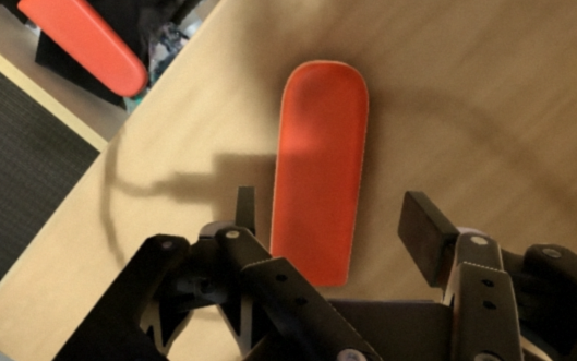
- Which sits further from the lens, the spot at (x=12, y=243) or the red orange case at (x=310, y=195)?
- Probably the spot at (x=12, y=243).
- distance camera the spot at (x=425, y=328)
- It's 9.1 centimeters away.
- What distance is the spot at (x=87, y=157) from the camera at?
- It's 97.1 centimeters away.
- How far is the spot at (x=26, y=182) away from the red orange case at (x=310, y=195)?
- About 105.5 centimeters.
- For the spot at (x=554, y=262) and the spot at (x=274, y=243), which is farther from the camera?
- The spot at (x=274, y=243), by depth.
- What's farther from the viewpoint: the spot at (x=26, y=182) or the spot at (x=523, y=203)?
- My answer is the spot at (x=26, y=182).
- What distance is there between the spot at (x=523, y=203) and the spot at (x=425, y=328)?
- That's roughly 16.9 centimeters.
